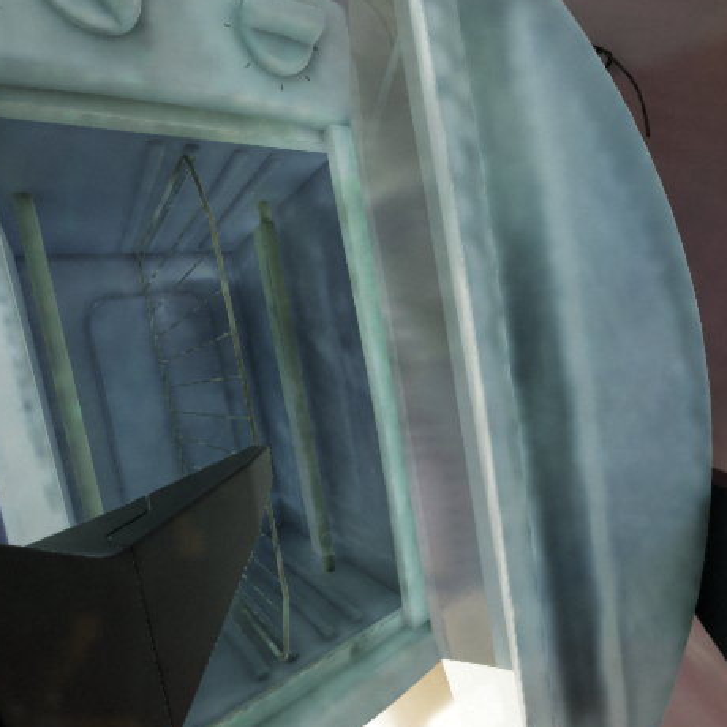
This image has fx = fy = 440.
> Check whether the distance from the camera to the white toaster oven seen at (x=323, y=272) is below 200 millimeters.
No
> How far from the white toaster oven seen at (x=323, y=272) is pixel (x=315, y=146)?
Roughly 74 millimeters in a straight line.
> Camera distance of pixel (x=342, y=604)?
Pixel (x=342, y=604) sits about 268 millimeters away.
> Is pixel (x=3, y=320) farther from the camera than pixel (x=509, y=522)?
Yes
> Roughly how far is pixel (x=342, y=604) from pixel (x=490, y=294) in the actual scene?
Around 259 millimeters.
> What distance is there between pixel (x=686, y=593) and pixel (x=3, y=320)?
About 208 millimeters apart.
> Need depth of pixel (x=686, y=593) from the camera.
Depth: 77 millimeters.
> is pixel (x=315, y=146) nearer to camera compared to pixel (x=490, y=294)
No
